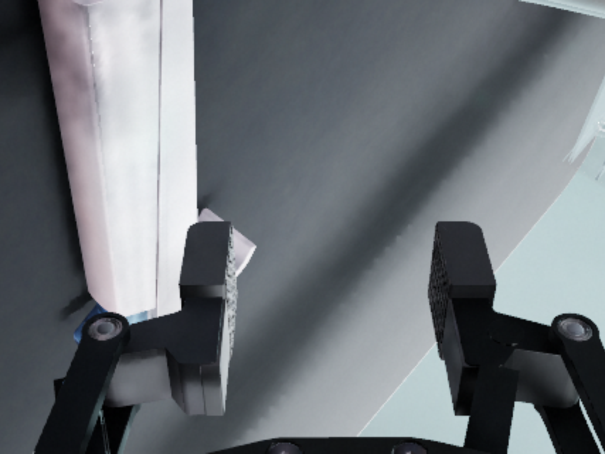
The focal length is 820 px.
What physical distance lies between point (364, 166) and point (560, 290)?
75.3cm

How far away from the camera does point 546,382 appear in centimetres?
13.1

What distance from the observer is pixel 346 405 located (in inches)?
23.94

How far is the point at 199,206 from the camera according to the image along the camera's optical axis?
26.0 centimetres

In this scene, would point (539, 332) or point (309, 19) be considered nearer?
point (539, 332)

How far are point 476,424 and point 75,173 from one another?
11.0 centimetres

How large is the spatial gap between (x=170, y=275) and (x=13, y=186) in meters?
0.049

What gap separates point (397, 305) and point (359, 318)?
6.7 cm

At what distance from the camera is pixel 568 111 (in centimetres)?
63.1

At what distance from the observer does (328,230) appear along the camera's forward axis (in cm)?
36.5

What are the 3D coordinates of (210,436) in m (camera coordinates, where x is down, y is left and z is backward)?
(0.103, 0.045, -0.401)

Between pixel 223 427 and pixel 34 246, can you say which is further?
pixel 223 427

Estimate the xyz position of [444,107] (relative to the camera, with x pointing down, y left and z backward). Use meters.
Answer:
(-0.058, -0.068, -0.392)

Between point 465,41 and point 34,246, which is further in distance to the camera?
point 465,41

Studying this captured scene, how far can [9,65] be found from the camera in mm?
166

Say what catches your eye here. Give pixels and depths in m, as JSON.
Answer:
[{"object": "low clear rack", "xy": [588, 152], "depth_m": 0.735}]

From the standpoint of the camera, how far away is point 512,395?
0.120 metres

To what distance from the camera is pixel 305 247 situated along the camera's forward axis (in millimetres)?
355
